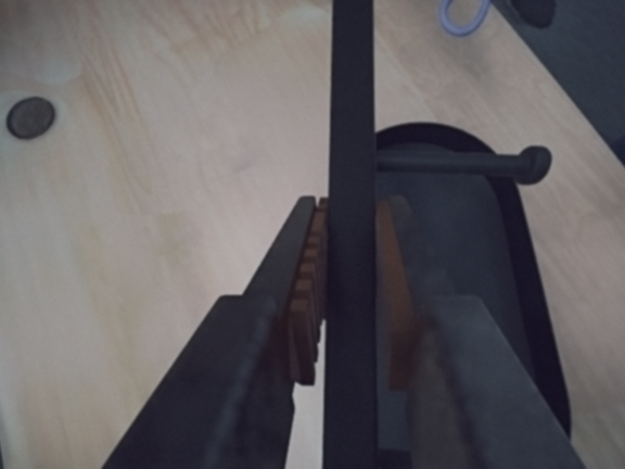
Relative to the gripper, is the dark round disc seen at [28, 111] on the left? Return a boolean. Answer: True
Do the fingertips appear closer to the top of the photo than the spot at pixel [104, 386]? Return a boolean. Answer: True.
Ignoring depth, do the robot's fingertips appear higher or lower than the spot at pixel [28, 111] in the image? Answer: The robot's fingertips are lower in the image.
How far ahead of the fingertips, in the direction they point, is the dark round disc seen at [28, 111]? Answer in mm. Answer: The along-axis distance from the fingertips to the dark round disc seen at [28, 111] works out to 261 mm.
